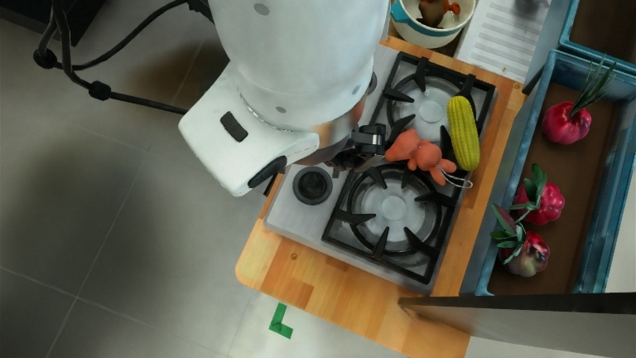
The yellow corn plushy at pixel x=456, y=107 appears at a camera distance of 53.5 cm.
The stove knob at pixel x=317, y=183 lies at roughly 54.3 cm from the camera.
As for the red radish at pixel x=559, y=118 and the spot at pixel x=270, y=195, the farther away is the spot at pixel x=270, y=195.
